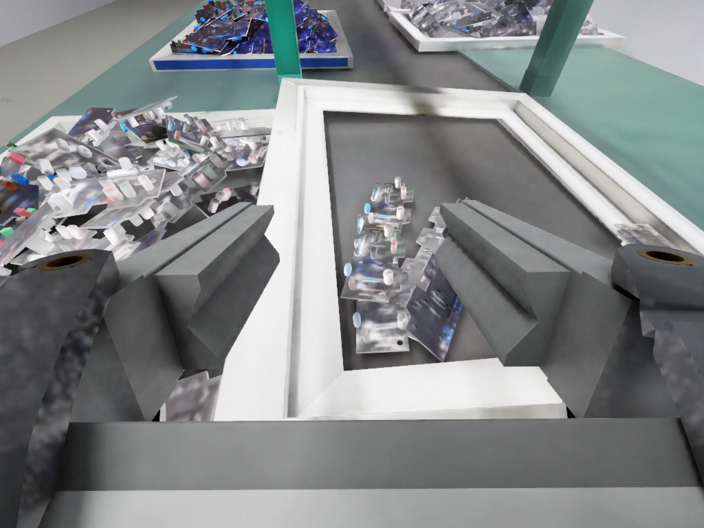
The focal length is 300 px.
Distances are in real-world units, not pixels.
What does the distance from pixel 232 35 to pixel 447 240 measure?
0.706m

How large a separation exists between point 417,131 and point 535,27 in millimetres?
569

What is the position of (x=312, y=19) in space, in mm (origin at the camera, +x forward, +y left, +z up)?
(637, 84, 520)

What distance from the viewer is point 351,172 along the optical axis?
35.1cm

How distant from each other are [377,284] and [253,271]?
133 mm

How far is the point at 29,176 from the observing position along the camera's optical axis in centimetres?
29.1

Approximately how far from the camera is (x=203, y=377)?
154mm

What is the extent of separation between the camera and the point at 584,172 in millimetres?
341

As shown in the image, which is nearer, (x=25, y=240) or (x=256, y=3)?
(x=25, y=240)

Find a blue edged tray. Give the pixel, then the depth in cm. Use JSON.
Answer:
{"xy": [254, 63], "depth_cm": 56.9}

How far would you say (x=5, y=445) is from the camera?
1.7 cm

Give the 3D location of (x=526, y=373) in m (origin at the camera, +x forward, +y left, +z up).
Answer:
(0.178, -0.104, -0.065)

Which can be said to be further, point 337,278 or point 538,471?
point 337,278

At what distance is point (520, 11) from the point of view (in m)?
0.713

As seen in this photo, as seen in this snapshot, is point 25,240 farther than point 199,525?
Yes

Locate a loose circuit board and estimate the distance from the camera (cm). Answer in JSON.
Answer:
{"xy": [146, 187], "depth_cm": 21.1}

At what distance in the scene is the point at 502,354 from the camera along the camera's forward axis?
0.060 meters

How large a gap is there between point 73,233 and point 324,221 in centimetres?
17.8

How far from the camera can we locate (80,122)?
36.0 cm
